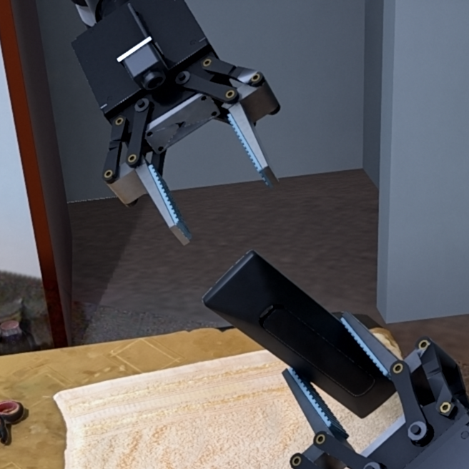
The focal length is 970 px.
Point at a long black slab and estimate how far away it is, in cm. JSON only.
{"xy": [237, 304], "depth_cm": 57.5}
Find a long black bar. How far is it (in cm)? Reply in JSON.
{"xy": [304, 337], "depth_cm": 60.3}
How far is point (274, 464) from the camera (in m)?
0.915
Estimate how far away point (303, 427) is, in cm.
96.2
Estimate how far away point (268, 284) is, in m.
0.573
